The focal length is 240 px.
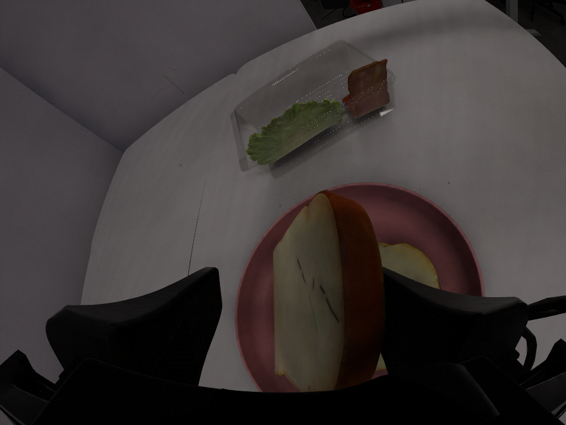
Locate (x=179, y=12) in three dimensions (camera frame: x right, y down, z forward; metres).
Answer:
(-0.230, -0.443, 0.378)

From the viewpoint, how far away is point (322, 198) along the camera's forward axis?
0.11 m

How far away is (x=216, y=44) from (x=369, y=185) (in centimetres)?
51.7

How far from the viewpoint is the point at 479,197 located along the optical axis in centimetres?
16.9

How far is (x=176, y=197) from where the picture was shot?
1.364ft

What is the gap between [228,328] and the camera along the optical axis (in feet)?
0.82

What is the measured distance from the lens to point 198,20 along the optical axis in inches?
15.90

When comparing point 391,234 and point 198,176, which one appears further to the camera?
point 198,176

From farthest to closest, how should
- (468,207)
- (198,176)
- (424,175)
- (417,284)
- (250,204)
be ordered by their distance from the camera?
(198,176), (250,204), (424,175), (468,207), (417,284)

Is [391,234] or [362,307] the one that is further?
[391,234]

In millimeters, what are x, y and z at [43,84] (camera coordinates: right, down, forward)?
(-804, -430, 451)

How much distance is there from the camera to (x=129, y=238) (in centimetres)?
47.0

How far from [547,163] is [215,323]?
1.000ft

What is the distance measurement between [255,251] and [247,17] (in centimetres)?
49.6

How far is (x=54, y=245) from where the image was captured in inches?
20.75

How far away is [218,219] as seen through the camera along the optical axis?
328 mm

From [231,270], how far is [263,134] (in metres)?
0.16

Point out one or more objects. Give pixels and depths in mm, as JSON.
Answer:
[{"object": "bread slice", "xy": [314, 286], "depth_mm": 106}, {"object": "green lettuce leaf", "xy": [274, 127], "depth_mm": 216}, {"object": "brown meat slice", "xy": [367, 81], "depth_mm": 202}]
